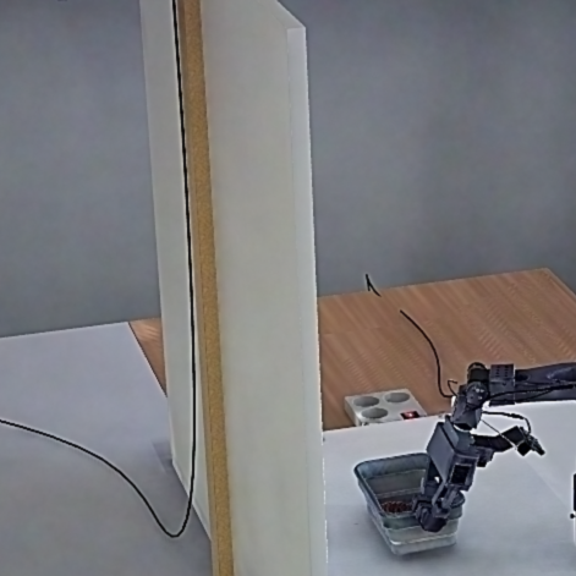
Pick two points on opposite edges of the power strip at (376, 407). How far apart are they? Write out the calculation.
Real span ≈ 10.1 cm
Endpoints: (347, 412), (418, 402)
Apparent span = √((418 - 347)² + (412 - 402)²) = 72 px
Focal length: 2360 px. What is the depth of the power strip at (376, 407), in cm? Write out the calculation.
Depth = focal length × real span / apparent span = 2360 × 10.1 / 72 = 331.1 cm
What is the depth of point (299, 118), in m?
2.23
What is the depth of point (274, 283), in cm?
240.5
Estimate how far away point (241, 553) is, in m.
2.80
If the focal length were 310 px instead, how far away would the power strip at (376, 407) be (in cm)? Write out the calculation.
Depth = focal length × real span / apparent span = 310 × 10.1 / 72 = 43.5 cm
